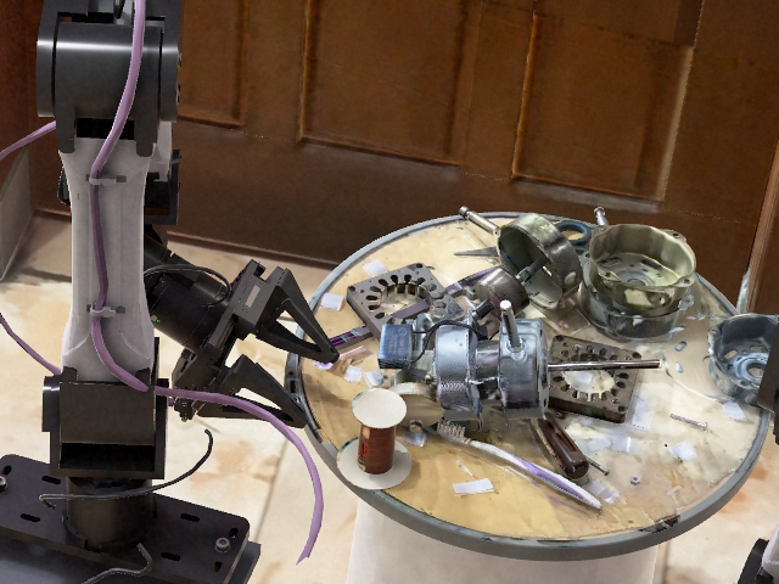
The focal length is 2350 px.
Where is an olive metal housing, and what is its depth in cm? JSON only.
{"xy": [633, 250], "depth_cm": 200.4}
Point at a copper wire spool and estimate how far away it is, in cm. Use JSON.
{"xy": [388, 467], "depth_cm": 182.8}
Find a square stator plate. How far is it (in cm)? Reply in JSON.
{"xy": [368, 303], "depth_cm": 194.4}
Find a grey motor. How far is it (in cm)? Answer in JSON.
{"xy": [444, 375], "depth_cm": 182.6}
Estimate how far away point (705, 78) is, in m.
2.425
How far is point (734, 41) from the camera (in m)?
2.388
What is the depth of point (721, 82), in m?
2.424
